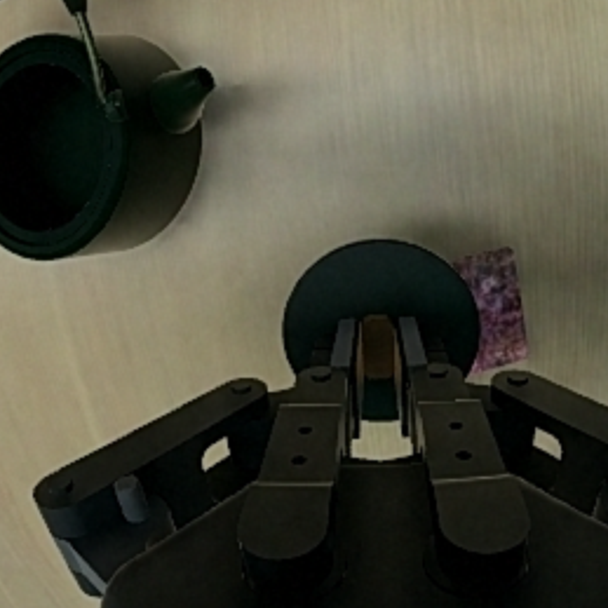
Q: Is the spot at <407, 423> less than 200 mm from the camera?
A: yes
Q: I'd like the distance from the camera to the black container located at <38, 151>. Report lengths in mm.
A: 206
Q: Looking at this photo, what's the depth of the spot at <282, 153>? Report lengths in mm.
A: 199
